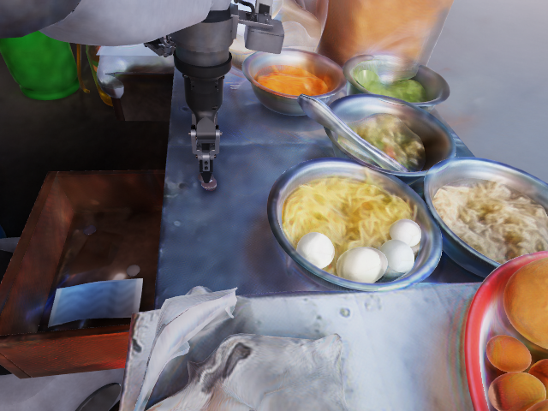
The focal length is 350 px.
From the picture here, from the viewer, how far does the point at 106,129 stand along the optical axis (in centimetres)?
176.2

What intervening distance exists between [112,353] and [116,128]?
152.9 centimetres

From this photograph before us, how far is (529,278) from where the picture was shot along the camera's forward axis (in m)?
0.33

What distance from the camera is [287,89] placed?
0.76 meters

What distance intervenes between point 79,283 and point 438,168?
652mm

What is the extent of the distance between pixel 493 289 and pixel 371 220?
0.18 metres

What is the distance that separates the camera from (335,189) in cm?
54.3

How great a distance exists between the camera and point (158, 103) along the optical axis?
0.99 meters

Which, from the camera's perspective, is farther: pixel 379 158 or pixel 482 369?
pixel 379 158

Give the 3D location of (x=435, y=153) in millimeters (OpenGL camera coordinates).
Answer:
(288, 93, -623)

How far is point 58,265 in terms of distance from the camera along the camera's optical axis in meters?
0.64

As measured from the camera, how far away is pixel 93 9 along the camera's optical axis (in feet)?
0.50

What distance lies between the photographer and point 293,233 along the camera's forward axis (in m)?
0.46

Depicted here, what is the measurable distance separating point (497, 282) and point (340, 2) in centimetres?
65.5

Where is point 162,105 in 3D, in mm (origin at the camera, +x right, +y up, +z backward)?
(-324, 289, -995)

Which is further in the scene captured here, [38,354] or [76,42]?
[38,354]
